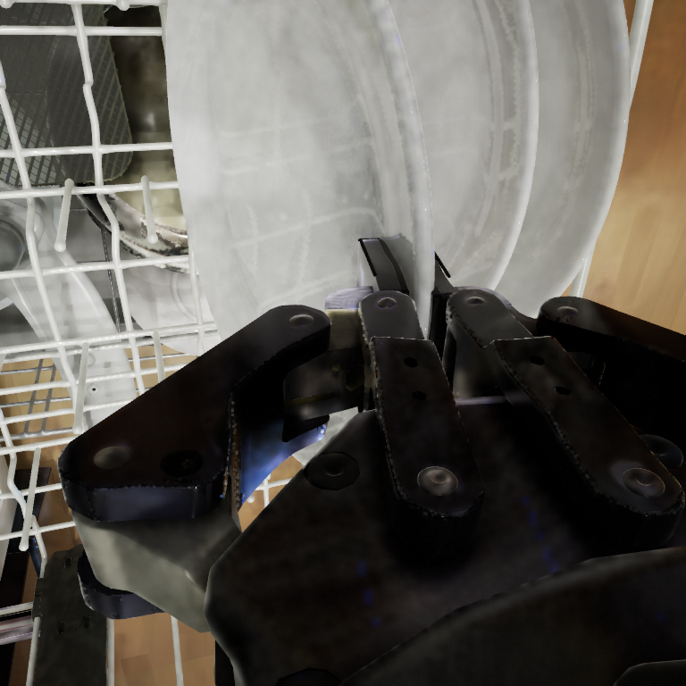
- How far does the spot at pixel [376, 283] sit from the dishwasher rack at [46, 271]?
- 248 mm
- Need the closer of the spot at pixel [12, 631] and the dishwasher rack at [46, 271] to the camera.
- The dishwasher rack at [46, 271]
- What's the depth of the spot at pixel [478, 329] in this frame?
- 119 mm
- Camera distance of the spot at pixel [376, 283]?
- 142 mm
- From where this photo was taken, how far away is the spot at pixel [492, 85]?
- 213 mm
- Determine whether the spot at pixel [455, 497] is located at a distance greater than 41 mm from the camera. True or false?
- True
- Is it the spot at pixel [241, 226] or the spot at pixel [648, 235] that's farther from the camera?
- The spot at pixel [648, 235]
